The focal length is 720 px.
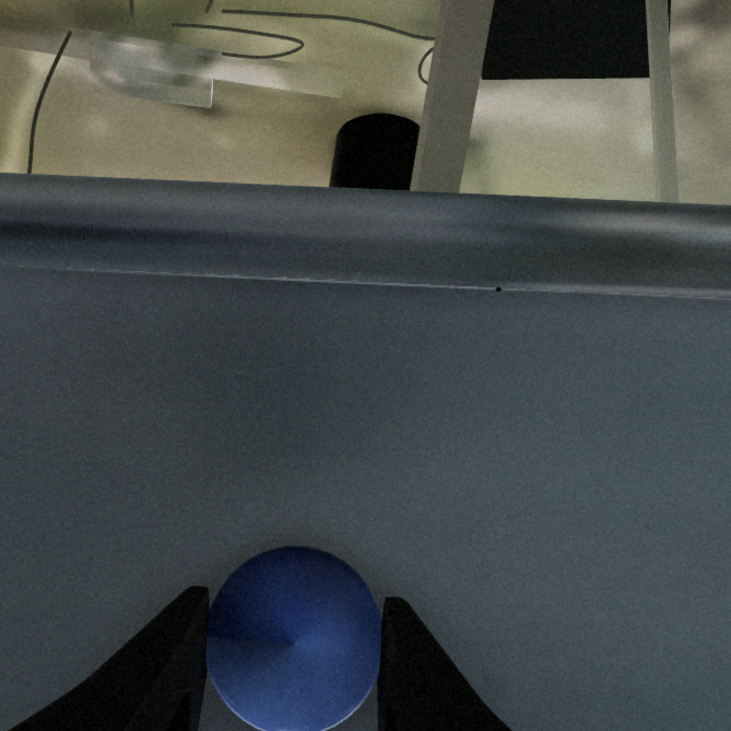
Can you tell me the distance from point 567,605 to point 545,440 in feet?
0.10

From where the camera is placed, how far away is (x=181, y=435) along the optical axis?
13.0 cm

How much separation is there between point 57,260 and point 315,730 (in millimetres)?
94

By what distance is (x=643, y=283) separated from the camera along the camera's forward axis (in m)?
0.14

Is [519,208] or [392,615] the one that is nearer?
[392,615]

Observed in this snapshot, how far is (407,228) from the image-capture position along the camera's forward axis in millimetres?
139

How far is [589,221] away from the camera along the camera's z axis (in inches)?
5.53

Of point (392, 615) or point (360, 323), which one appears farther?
point (360, 323)

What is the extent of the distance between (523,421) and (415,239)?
0.04 meters

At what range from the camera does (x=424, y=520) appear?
0.13 m

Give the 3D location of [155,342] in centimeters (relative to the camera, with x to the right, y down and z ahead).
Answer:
(-4.0, -0.4, 13.4)

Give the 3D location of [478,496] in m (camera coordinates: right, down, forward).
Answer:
(0.020, 0.024, 0.132)

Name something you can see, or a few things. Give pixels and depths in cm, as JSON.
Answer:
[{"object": "blue magnet", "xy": [284, 637], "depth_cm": 10.6}]

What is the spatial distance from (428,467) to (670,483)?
0.04m

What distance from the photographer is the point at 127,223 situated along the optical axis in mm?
136

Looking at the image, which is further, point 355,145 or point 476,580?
point 355,145

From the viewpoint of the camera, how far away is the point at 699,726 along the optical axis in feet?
0.41

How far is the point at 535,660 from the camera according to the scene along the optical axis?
126 millimetres
